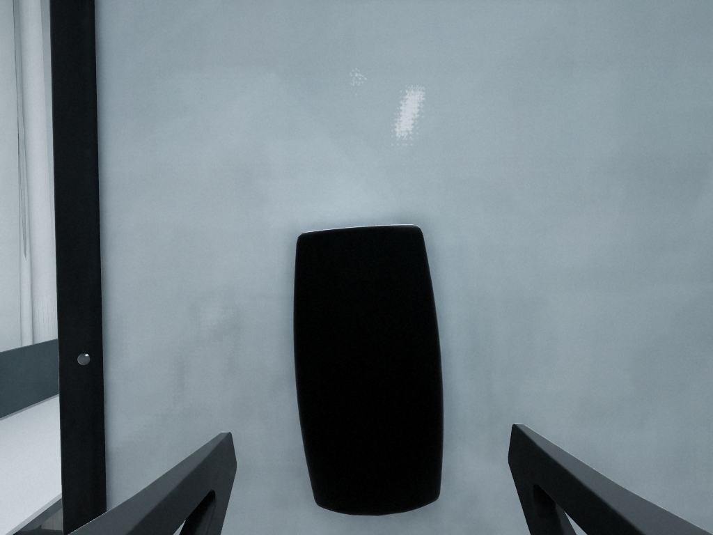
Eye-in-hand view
<question>Before I pick it up, is the black board eraser located at (361, 359) wider than 0.03 metres?</question>
<answer>Yes.</answer>
<question>Looking at this picture, how long is the black board eraser located at (361, 359)? Round it.</question>
<answer>Probably 0.11 metres.</answer>
